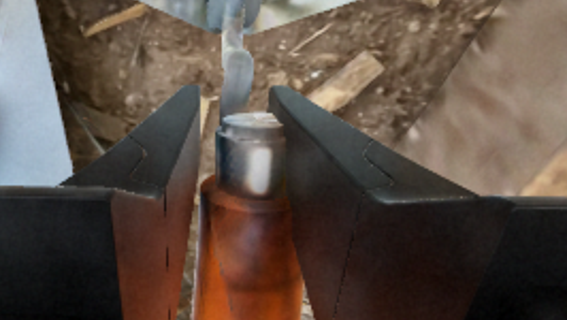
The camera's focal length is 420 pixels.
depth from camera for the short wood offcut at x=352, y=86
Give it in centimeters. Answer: roughly 21 cm
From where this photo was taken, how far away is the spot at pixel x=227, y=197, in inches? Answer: roughly 4 in
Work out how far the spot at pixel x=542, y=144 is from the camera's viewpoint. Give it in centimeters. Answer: roughly 17 cm
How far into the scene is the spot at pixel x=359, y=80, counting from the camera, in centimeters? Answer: roughly 21 cm
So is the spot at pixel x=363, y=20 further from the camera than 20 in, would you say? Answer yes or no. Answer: no
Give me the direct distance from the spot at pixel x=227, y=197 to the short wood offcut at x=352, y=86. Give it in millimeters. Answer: roughly 130 mm
